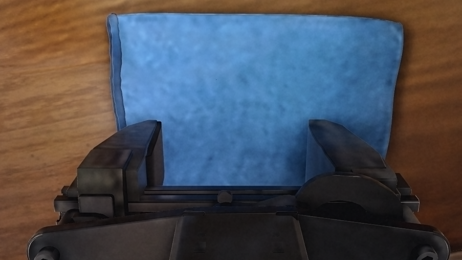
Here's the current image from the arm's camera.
**How far must the fingertips go to be at the surface at (451,139)?**
The surface at (451,139) is 8.5 centimeters away.

**From the jaws, how far left or right is the surface at (59,81)?**
I'd say 6.5 centimeters to the left.

**is the gripper right of the surface at (444,15)
Return a boolean.**
False

**How much does the wrist need to advance for the fingertips to be even with the surface at (59,81)?**
1.2 centimeters in the pointing direction.

**What's the camera depth reading for the surface at (444,15)?**
Estimated at 17.6 centimeters.

